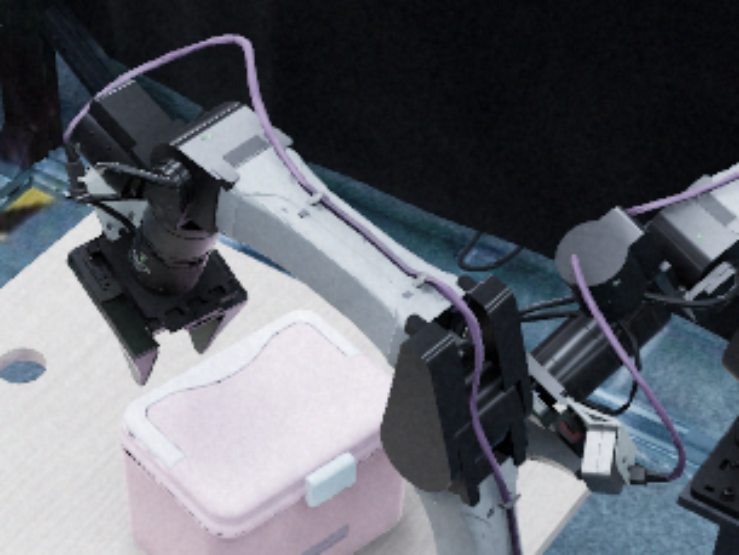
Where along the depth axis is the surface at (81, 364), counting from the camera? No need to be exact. Around 1.9 metres
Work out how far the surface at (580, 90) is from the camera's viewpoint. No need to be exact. Around 2.4 metres
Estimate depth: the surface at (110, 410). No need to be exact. Around 1.9 metres
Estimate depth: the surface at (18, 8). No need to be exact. Around 2.9 metres
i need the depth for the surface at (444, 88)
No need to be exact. Around 2.5 metres
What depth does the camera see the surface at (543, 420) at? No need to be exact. Around 1.5 metres
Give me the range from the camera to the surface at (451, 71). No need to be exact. Around 2.5 metres
